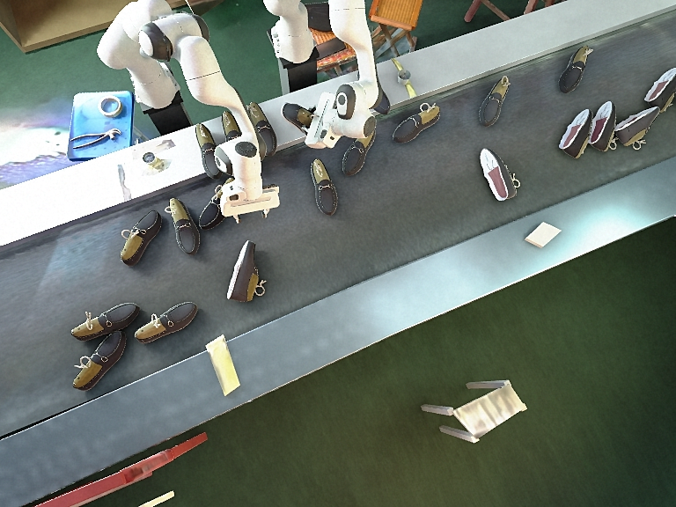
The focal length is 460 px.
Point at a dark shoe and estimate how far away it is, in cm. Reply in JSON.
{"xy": [249, 277], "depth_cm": 173.1}
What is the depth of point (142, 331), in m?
1.63
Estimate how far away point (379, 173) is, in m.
1.94
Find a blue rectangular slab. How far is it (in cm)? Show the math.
Pixel: (84, 117)
Opposite edges: (70, 126), (133, 126)
Apparent span = 133 - 70 = 63 px
Actual span ≈ 26.5 cm
Distance from the camera = focal length * actual span / apparent span = 460 * 26.5 / 63 = 193.5 cm
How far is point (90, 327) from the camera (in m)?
1.63
